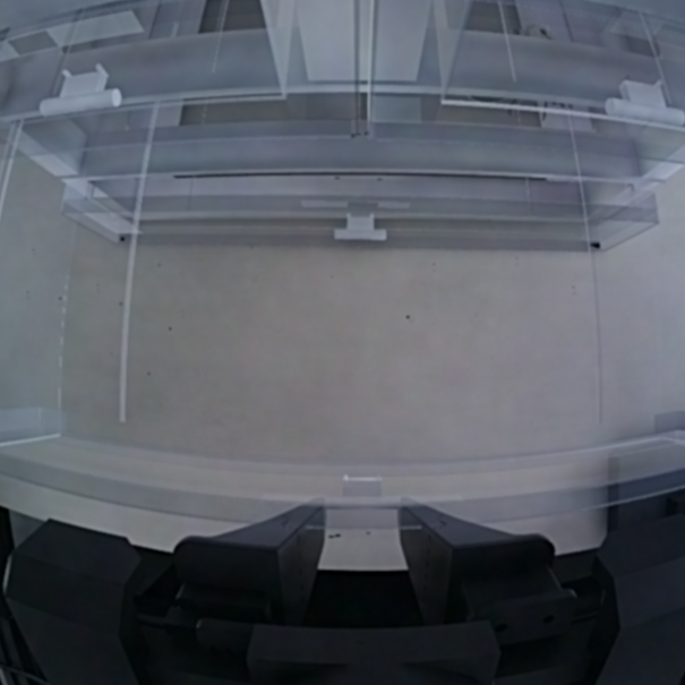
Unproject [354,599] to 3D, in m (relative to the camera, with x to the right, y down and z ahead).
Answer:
(0.015, 0.377, 0.611)

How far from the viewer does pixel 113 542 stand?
10.4 cm

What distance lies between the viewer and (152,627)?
0.10 metres

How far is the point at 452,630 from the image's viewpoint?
3.25 inches

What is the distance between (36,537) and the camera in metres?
0.10

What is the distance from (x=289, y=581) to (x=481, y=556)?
5.3cm

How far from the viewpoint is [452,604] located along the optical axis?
0.371 ft

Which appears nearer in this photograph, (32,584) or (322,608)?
(32,584)

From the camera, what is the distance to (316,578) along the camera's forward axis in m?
0.69

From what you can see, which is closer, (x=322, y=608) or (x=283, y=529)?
(x=283, y=529)

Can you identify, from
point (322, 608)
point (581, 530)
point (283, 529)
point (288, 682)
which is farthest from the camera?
point (322, 608)

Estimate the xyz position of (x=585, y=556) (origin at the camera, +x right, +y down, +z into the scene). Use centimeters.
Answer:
(59.7, 57.0, 99.1)

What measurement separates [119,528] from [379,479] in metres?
0.22

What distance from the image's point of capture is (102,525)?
11.21 inches

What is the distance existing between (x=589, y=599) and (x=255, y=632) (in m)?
0.32

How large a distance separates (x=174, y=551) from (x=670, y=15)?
0.18 meters

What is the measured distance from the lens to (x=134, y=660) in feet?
0.28
